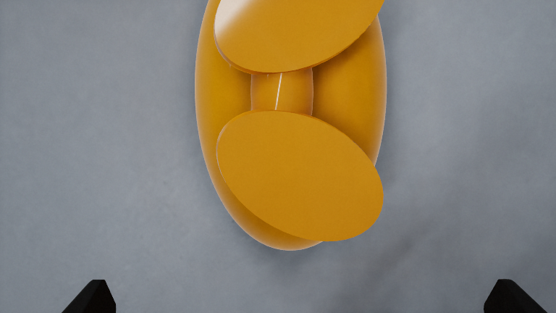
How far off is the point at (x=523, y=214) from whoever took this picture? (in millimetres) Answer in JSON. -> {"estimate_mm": 208}
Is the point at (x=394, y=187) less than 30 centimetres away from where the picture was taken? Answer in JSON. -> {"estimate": true}
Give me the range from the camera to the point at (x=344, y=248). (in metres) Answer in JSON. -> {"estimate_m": 0.21}
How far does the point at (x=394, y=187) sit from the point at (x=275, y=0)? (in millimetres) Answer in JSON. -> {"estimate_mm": 110}
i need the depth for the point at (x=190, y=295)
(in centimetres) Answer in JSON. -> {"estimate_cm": 21}
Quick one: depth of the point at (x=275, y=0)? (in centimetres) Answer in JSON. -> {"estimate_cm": 13}
